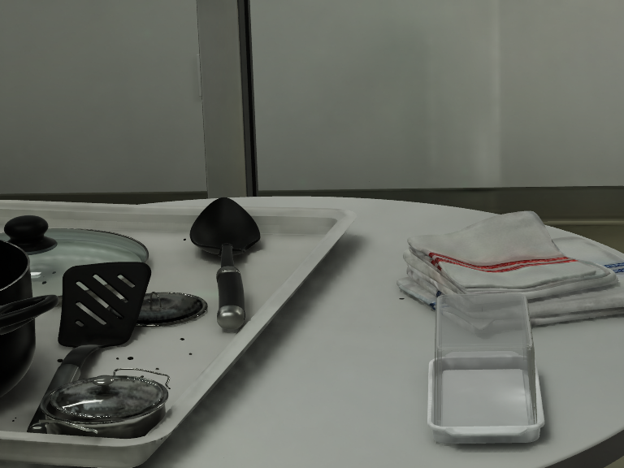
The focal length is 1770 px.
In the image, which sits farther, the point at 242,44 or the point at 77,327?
the point at 242,44

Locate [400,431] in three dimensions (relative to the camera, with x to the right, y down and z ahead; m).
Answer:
(0.071, 0.158, 1.414)

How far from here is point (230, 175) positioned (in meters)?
2.819

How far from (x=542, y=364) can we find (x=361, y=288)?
0.279 metres

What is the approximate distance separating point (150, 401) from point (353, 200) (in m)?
0.744

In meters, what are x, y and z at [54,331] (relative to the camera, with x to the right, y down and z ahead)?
(-0.243, 0.092, 1.673)

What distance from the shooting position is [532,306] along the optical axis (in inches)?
64.38

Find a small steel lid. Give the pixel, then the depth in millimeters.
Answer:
(171, 304), 1714 millimeters

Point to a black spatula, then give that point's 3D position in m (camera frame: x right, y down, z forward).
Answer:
(66, 373), at (-0.210, 0.119, 1.509)

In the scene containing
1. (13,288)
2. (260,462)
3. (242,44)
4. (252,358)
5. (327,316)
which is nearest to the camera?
(260,462)

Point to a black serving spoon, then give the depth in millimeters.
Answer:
(230, 238), 1911 millimeters

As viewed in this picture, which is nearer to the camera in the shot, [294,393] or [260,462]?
[260,462]

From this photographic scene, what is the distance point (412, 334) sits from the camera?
163.4 centimetres

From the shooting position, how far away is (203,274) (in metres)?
1.823

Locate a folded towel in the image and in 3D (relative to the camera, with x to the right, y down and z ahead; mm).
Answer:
(496, 240), at (181, 7, 1733)

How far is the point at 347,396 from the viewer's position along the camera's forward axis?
1.493 metres

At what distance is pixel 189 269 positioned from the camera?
184.0 centimetres

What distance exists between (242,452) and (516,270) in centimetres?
41.0

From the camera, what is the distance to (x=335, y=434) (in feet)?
4.644

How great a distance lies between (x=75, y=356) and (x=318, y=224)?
452 mm

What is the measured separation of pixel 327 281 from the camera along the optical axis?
179.7cm
